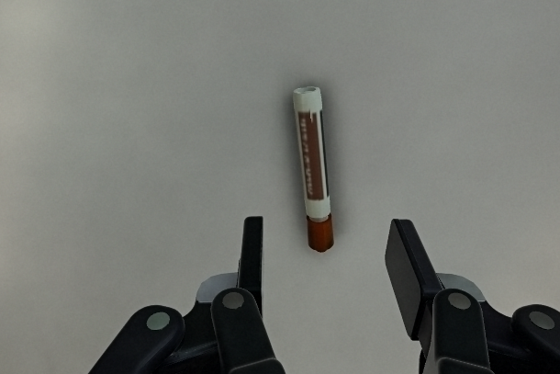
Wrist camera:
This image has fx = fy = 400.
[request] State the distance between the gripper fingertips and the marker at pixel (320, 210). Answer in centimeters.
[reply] approximately 12.5 centimeters
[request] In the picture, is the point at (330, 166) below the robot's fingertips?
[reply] no
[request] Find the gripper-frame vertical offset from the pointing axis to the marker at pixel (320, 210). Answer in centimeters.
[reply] down 6.2 centimeters
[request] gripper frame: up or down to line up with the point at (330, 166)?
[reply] down
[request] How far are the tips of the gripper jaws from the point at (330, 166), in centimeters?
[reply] approximately 13.5 centimeters
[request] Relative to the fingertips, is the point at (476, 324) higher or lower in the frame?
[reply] lower
